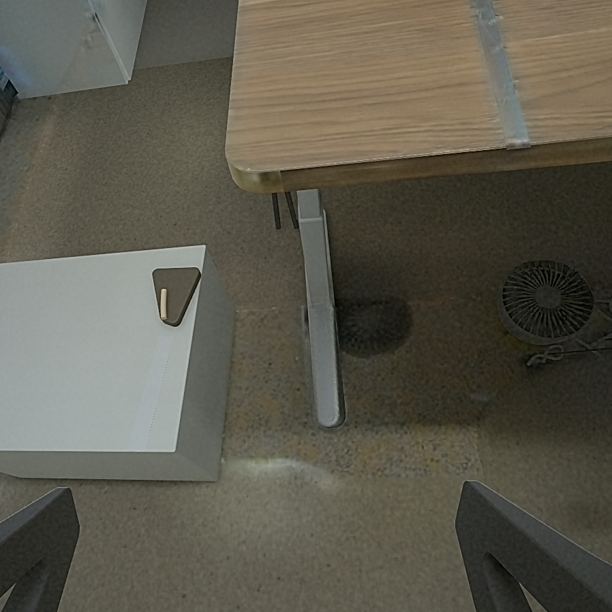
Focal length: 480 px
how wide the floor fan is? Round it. 9 in
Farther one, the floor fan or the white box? the floor fan
